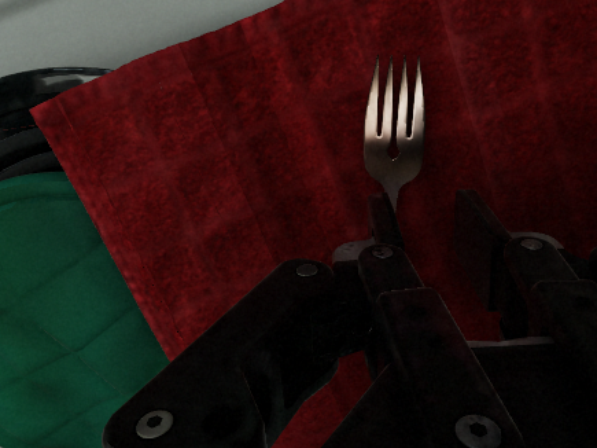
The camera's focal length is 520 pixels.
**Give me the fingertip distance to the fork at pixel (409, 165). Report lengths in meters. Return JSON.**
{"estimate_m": 0.059}

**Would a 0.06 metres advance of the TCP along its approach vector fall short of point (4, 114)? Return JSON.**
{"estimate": true}

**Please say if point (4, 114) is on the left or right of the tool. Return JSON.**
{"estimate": "left"}

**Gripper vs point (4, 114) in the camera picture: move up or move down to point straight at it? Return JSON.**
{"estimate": "up"}

